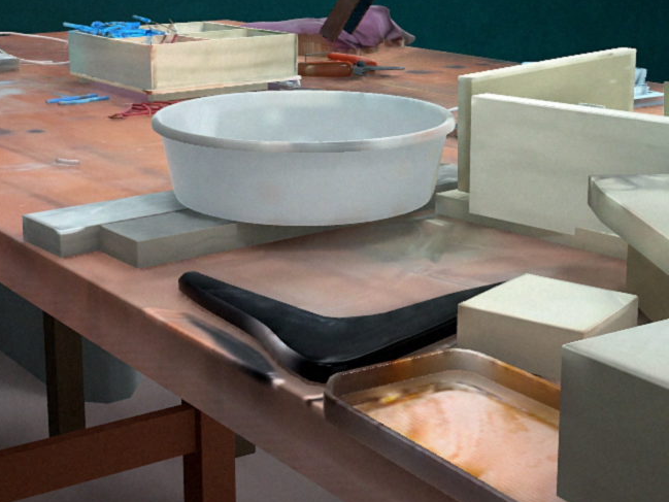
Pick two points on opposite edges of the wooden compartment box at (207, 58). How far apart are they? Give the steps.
Physical size ≈ 25.4 cm
Edge pixels: (70, 68), (297, 53)
Apparent size = √((297 − 70)² + (68 − 53)²) = 227 px
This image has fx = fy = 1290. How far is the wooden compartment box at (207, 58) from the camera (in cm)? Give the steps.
Distance from the camera = focal length × physical size ÷ apparent size = 1290 × 25.4 ÷ 227 = 144.3 cm
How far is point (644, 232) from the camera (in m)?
0.585
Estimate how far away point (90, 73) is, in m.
1.401
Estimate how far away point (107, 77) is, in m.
1.369
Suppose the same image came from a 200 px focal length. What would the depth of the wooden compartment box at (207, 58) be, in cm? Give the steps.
Distance from the camera = focal length × physical size ÷ apparent size = 200 × 25.4 ÷ 227 = 22.4 cm
